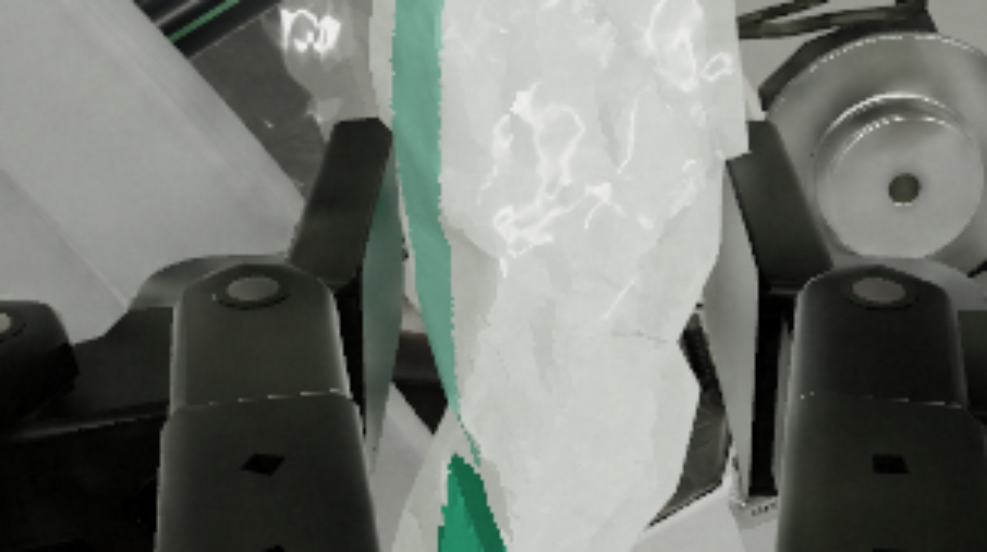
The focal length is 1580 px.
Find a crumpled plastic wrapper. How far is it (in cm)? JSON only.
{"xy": [534, 151], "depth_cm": 14.4}
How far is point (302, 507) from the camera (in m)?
0.086
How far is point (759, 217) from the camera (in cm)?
13.6
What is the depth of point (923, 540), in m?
0.083
